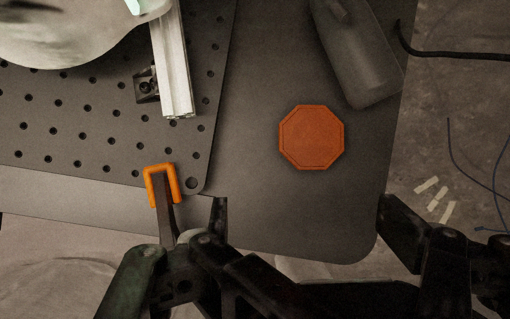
Which direction along the image's vertical axis must the gripper shift to point at the dark grey rounded block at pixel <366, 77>? Answer: up
Is pixel <232, 11> less than 0.3 m away from the gripper tips or not? Return a boolean. Answer: true
The dark grey rounded block: how far in front of the fingers, along the direction the hand points? Answer in m. Answer: 0.110 m
What planar nudge makes the fingers point straight at pixel <509, 57>? Answer in m. Answer: right 0.139 m and up 0.078 m
In this wrist-cam shot, is the dark grey rounded block on the left or the right side of the fingers? Answer: right
